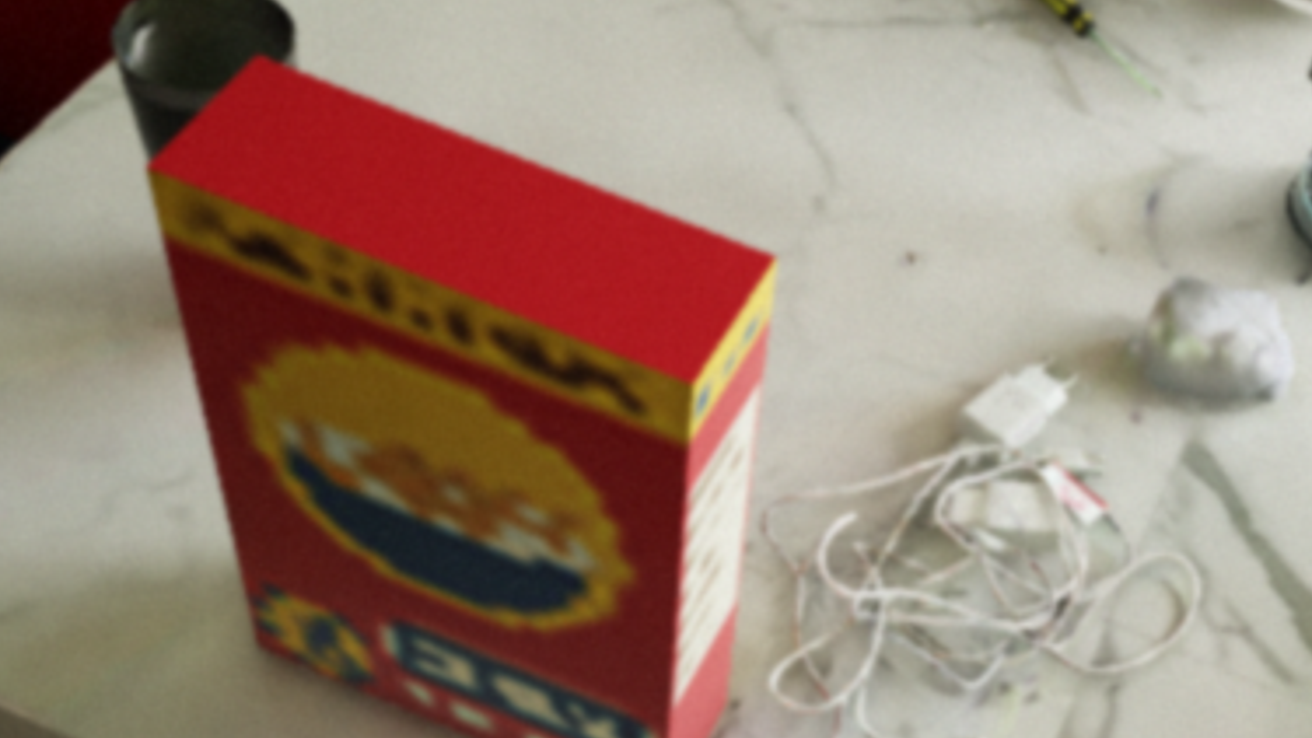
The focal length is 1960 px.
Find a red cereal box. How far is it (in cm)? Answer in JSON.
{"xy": [495, 327], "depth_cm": 69.3}
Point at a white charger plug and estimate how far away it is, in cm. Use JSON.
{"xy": [1002, 403], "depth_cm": 108.1}
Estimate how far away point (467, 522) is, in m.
0.79
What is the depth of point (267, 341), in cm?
75.0
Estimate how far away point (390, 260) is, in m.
0.69
